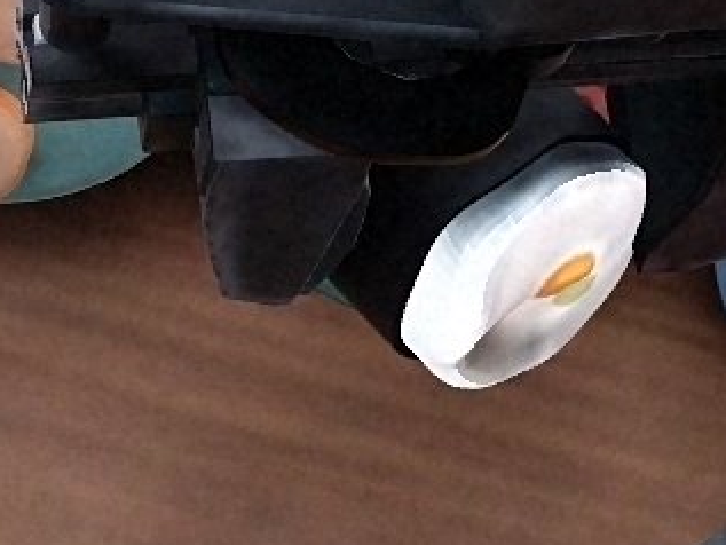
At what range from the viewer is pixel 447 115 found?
0.744ft

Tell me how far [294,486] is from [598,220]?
77mm

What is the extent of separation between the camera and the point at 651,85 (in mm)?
272

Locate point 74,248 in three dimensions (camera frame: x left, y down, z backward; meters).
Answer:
(0.038, -0.003, -0.350)

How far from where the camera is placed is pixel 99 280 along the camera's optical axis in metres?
0.348

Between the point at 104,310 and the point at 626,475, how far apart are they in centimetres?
7.2

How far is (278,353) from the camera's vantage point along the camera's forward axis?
0.347m

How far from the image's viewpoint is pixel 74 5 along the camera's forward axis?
21.5 centimetres

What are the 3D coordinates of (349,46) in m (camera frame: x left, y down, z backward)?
(0.001, -0.020, -0.232)

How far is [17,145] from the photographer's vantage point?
1.046 ft

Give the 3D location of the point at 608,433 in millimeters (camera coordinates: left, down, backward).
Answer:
(-33, 22, -353)

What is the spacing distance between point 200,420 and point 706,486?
0.227 feet

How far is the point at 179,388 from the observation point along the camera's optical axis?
0.339 metres

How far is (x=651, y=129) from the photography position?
0.896 feet

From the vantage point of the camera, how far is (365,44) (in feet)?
0.764
